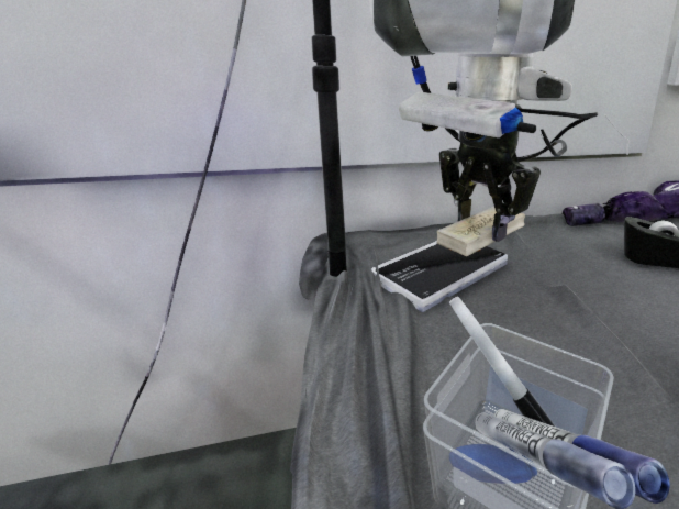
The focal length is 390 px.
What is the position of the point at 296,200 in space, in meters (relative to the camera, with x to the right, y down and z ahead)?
(-0.067, -0.105, 0.714)

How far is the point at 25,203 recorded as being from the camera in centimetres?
69.3

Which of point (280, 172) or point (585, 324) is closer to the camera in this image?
point (585, 324)

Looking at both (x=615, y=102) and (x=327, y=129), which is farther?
(x=615, y=102)

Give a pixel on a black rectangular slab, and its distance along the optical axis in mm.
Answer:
(411, 269), 567 mm

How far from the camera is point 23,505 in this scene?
364 mm

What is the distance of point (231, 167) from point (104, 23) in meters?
0.25

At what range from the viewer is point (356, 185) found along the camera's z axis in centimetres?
70.7

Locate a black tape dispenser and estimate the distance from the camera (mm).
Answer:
(646, 251), 535 mm

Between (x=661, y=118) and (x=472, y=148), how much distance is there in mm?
580

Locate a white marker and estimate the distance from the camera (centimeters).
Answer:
[471,324], 29.4 centimeters

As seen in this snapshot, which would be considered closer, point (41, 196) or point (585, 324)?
point (585, 324)

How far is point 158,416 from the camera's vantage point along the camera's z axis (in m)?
0.90

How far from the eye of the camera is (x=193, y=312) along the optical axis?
2.631ft

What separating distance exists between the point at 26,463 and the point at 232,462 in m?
0.75

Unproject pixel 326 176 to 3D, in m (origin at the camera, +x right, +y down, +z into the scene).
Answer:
(-0.011, -0.114, 0.544)

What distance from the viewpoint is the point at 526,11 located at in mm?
265

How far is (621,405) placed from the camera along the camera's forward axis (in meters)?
0.35

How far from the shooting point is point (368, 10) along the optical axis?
570mm

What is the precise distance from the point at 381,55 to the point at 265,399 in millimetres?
716
